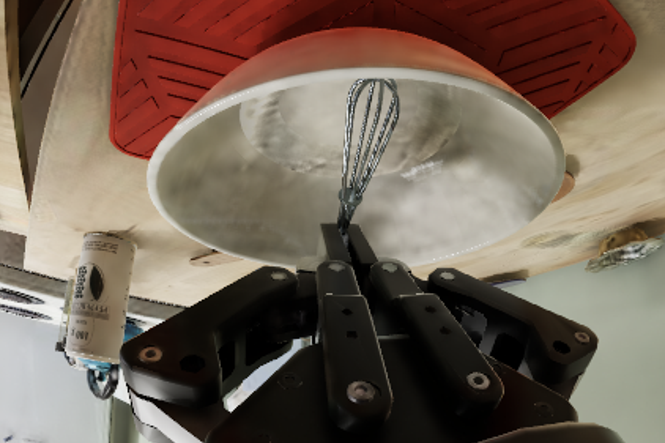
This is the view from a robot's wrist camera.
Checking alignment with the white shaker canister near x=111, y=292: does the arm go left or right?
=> Left, I think.
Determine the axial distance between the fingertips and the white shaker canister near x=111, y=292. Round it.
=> Around 12 cm forward.
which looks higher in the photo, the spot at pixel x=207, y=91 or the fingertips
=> The spot at pixel x=207, y=91 is higher in the photo.
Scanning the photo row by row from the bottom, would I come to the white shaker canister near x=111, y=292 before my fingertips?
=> Yes.
